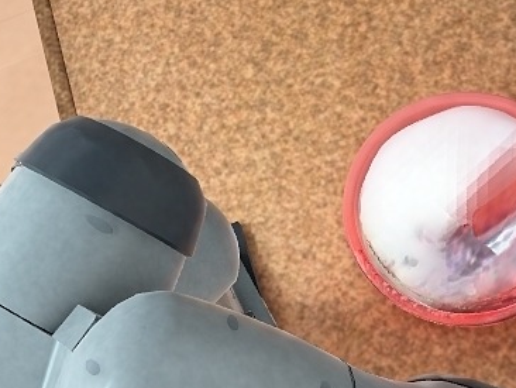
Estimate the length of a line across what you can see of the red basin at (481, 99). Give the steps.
Actual size: about 25.3 cm
Opposite edges: (467, 92), (467, 326)
Apparent size = 326 - 92 = 234 px
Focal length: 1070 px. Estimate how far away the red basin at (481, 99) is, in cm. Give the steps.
Distance = focal length * actual size / apparent size = 1070 * 25.3 / 234 = 115.7 cm
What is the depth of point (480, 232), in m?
1.09
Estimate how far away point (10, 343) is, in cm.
49.7
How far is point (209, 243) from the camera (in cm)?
83.2
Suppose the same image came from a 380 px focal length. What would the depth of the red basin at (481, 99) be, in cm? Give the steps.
Distance = focal length * actual size / apparent size = 380 * 25.3 / 234 = 41.1 cm
